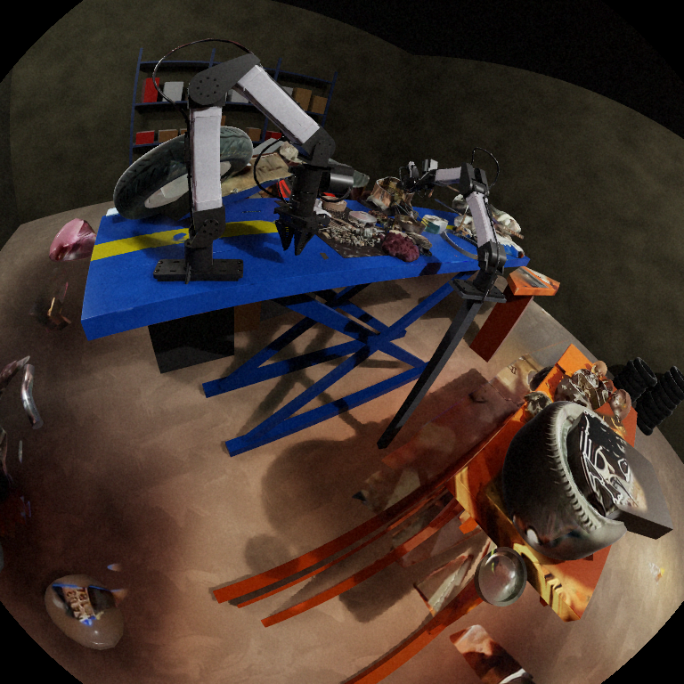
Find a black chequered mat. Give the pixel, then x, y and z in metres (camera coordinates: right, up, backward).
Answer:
(358, 252), at (0.048, 0.263, -0.840)

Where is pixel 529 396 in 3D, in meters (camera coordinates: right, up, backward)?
(0.665, -0.194, -0.891)

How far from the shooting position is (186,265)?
54.4cm

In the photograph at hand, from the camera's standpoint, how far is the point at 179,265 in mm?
558

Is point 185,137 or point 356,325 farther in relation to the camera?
point 356,325

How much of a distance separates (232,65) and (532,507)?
39.85 inches

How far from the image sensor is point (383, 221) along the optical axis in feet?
3.75

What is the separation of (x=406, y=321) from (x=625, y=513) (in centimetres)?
114.3

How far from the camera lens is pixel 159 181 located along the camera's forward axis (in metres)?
0.52

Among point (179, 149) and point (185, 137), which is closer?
point (185, 137)

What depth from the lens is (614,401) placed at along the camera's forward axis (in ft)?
3.28

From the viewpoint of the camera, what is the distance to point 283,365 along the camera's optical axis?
5.508 feet

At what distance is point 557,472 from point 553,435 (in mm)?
98

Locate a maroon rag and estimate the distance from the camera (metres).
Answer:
(397, 248), 0.866 metres

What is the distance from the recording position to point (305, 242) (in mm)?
651

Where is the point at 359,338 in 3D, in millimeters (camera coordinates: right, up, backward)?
(74, 13, -1266)

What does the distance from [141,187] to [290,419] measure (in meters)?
1.20

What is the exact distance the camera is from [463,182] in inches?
32.87

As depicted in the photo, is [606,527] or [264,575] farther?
[264,575]
